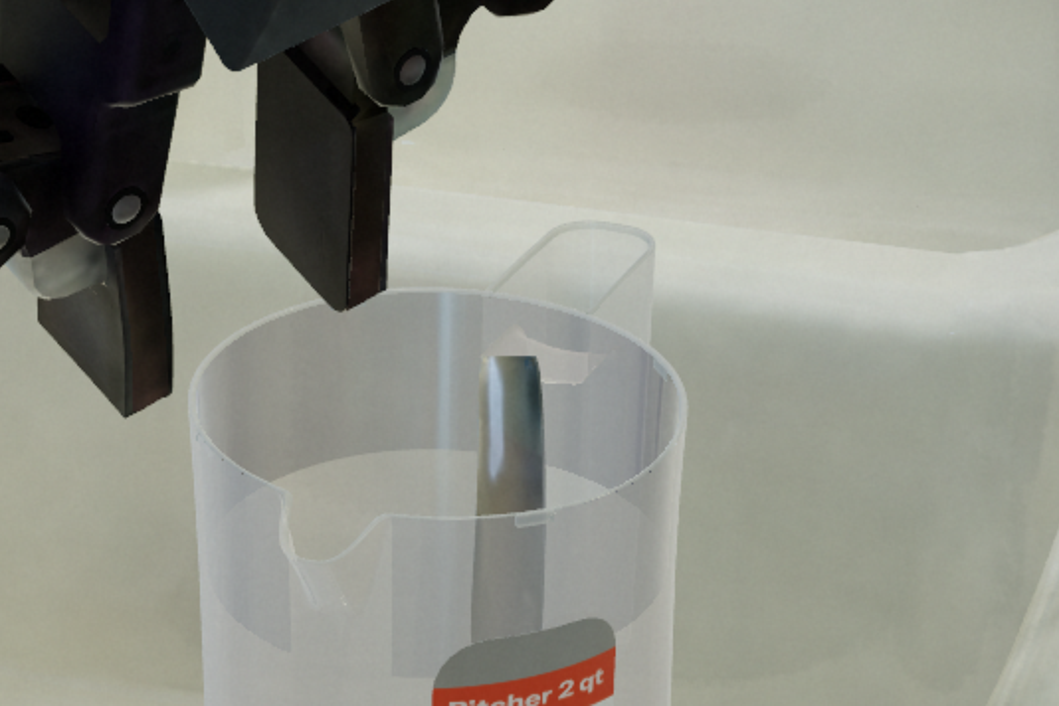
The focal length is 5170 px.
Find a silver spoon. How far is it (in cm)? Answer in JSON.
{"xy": [503, 436], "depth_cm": 133.8}
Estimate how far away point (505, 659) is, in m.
1.24
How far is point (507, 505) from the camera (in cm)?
133.8
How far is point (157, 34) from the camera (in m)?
0.61
